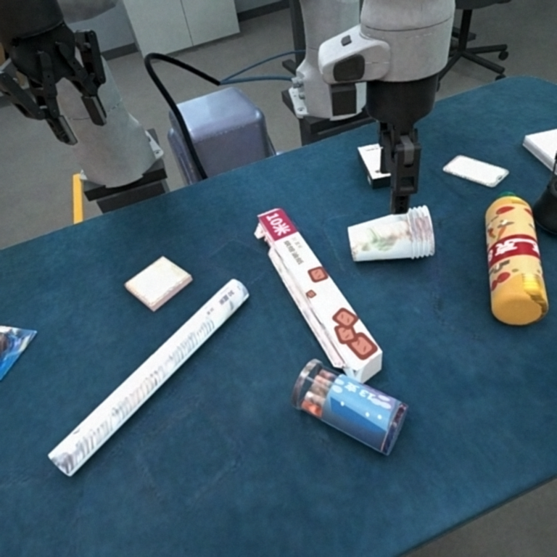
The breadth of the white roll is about 0.03 m.
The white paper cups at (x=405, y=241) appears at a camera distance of 0.58 m.
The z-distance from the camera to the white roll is 0.49 m.
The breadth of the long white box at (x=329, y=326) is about 0.06 m.
